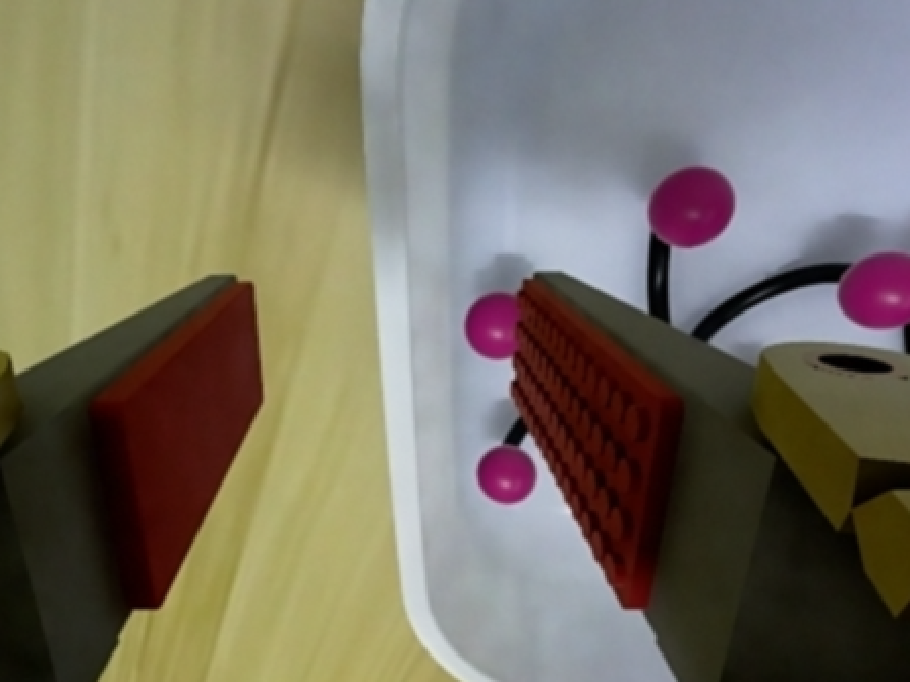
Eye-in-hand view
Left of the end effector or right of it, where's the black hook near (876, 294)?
right
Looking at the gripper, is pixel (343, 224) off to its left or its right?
left
